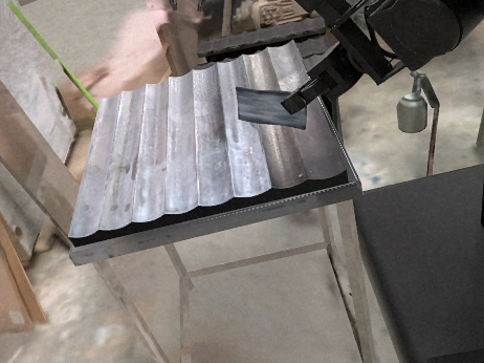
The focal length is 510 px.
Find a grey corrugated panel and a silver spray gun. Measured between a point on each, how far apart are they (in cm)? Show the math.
Grey corrugated panel: at (170, 164), depth ≈ 97.3 cm
Silver spray gun: at (413, 104), depth ≈ 183.9 cm
Offset in the image plane ≈ 89.9 cm
Depth offset = 183.9 - 97.3 = 86.6 cm
Straight-line distance = √(offset in the image plane² + depth offset²) = √(89.9² + 86.6²) = 124.8 cm
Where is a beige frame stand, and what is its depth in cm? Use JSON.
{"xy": [349, 292], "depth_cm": 140.6}
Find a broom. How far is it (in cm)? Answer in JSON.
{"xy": [78, 85], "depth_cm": 230.0}
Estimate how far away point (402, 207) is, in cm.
137.0
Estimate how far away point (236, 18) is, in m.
2.420
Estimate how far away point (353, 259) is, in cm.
97.3
